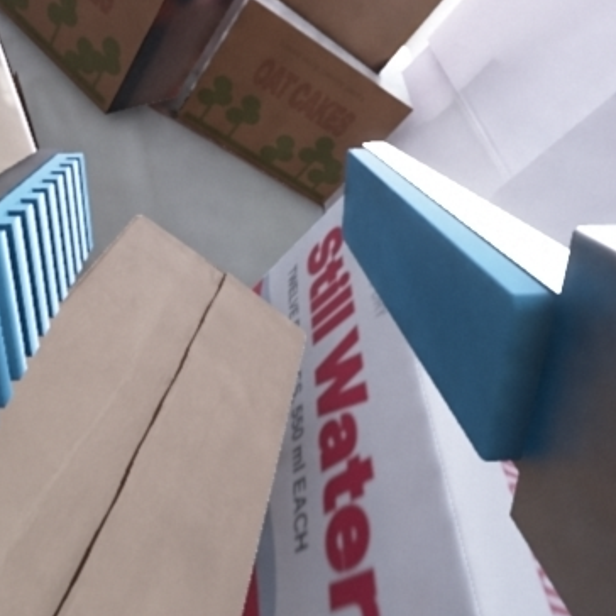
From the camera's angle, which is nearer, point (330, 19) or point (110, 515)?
point (110, 515)

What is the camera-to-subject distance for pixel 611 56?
38.1 cm

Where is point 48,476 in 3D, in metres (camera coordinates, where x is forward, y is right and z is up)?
(0.161, -0.081, -0.049)

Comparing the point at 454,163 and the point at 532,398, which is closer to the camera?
the point at 532,398

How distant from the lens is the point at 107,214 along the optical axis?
42.0 centimetres

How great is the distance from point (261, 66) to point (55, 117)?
22.9cm

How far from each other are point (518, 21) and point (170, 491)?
532 millimetres

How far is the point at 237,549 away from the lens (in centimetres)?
19.2

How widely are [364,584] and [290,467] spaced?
3.02 inches

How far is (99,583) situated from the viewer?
6.17 inches

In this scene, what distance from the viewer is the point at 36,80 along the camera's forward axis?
447mm

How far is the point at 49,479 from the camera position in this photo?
0.161 metres

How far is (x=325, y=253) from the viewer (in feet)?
1.139

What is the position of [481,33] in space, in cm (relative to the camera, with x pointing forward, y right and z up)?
(53.7, 19.0, 30.9)

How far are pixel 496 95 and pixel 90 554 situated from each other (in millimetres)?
484

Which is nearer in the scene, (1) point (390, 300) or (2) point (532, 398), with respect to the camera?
(2) point (532, 398)

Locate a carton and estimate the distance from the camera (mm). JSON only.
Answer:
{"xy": [112, 7], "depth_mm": 418}

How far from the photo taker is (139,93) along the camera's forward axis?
1.656 ft
